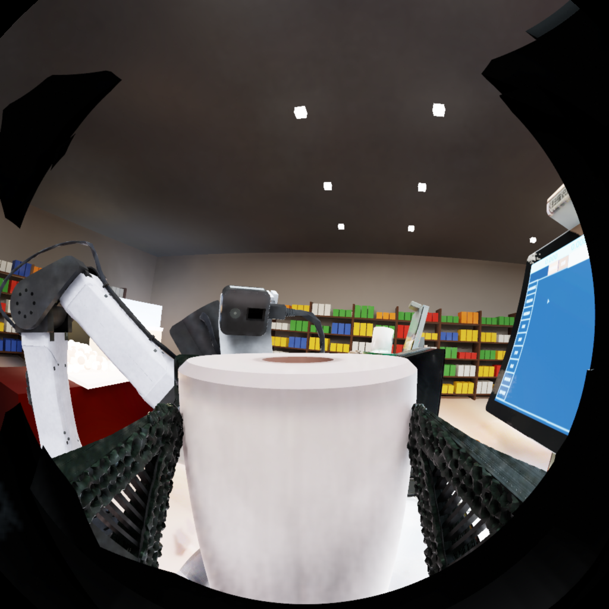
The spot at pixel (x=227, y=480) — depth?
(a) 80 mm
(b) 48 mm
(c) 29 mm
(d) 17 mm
(a) 80 mm
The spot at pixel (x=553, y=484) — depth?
8 mm
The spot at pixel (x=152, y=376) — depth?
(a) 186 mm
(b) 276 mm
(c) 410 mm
(b) 276 mm
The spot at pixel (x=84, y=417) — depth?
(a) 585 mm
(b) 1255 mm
(b) 1255 mm
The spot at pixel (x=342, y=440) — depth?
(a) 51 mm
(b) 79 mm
(b) 79 mm
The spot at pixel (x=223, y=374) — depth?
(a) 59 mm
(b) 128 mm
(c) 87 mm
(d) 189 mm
(c) 87 mm
